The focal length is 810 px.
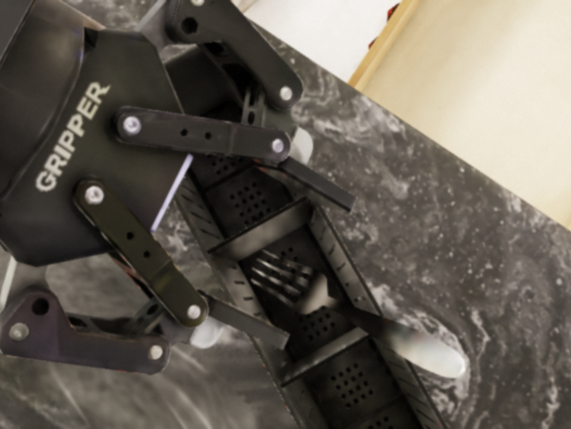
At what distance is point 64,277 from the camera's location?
1.633 feet

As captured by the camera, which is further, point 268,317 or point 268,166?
point 268,317

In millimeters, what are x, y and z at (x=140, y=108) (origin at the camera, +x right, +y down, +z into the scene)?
(-47, -34, 261)

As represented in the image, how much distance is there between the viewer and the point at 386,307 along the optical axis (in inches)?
19.23

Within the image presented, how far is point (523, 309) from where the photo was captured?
48.5cm

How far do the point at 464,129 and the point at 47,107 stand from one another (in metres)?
0.476

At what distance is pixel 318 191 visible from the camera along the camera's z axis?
0.307 metres

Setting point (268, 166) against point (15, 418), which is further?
point (15, 418)

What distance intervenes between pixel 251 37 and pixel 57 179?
8.2cm

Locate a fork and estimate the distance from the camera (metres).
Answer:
(418, 343), 0.346 metres

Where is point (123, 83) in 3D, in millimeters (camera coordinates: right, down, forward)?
(-53, -42, 263)

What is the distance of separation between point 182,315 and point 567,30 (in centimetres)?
49.4

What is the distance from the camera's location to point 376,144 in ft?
1.640

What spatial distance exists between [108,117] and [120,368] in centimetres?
8.5

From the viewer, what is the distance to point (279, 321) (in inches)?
18.99

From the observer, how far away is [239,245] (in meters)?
0.418

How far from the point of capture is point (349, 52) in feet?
2.118

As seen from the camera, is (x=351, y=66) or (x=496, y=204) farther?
(x=351, y=66)
